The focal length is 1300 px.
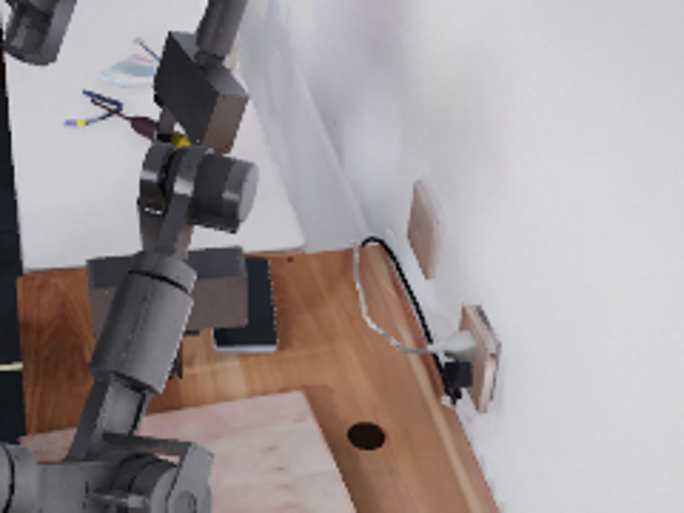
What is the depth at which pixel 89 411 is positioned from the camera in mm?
1127

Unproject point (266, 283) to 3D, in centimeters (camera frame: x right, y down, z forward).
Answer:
(-9.7, 3.5, 164.9)

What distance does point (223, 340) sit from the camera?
1559 mm

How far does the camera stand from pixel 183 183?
119.0cm

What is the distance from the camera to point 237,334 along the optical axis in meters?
1.569

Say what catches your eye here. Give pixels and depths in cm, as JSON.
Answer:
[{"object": "wall socket", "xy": [483, 391], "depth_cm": 138.9}, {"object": "light switch plate", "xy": [423, 229], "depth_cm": 156.9}]

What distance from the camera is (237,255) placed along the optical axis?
135.0cm

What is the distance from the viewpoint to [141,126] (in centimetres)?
189.9

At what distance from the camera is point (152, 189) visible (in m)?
1.204

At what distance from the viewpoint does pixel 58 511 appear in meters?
1.006

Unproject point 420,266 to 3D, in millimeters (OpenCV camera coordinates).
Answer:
(93, 13, 1594)
